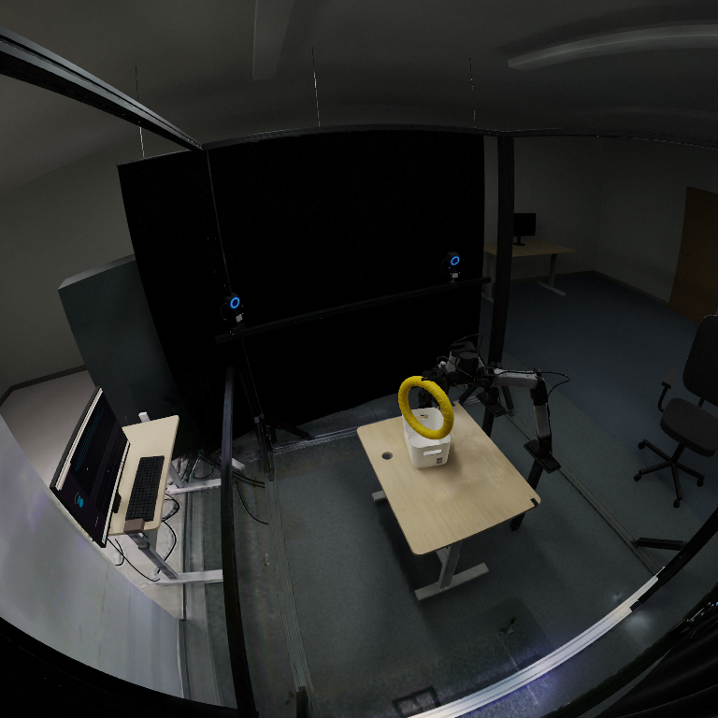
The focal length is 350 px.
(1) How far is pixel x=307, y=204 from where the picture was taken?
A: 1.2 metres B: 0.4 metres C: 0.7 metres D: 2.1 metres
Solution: D: 2.1 metres
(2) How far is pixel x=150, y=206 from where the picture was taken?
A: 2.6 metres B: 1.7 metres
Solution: B: 1.7 metres
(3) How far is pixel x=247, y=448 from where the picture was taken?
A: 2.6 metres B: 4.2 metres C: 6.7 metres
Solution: A: 2.6 metres
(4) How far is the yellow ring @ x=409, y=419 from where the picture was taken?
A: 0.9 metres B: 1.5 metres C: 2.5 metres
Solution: B: 1.5 metres
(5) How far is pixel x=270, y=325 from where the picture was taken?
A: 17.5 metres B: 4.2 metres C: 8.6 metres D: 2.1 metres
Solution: D: 2.1 metres
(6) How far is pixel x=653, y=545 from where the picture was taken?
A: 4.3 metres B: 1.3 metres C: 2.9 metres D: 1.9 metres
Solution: B: 1.3 metres
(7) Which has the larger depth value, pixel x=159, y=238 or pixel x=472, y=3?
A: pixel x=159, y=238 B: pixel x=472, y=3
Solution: A: pixel x=159, y=238
